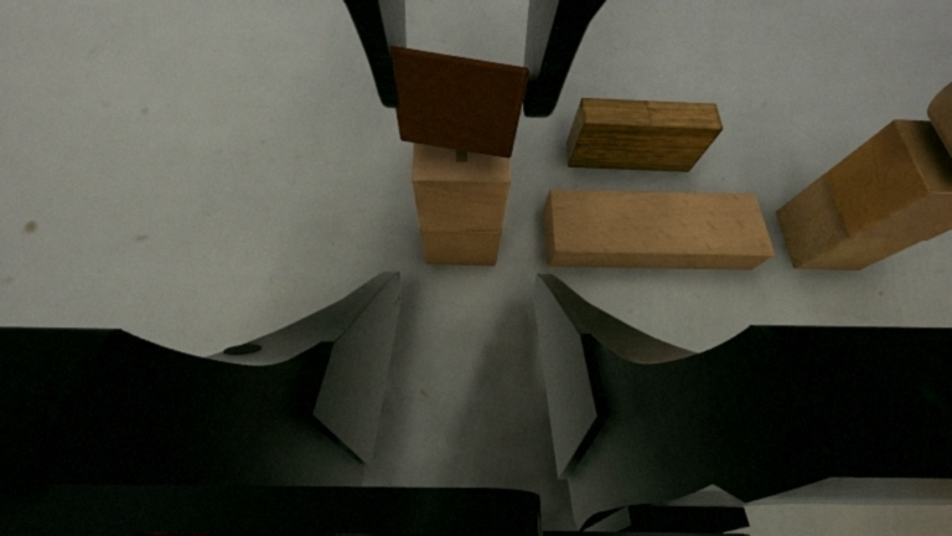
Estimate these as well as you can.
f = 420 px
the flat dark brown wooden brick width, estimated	32 mm
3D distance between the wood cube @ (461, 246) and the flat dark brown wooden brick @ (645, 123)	94 mm
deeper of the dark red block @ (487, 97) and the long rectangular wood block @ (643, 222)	the long rectangular wood block
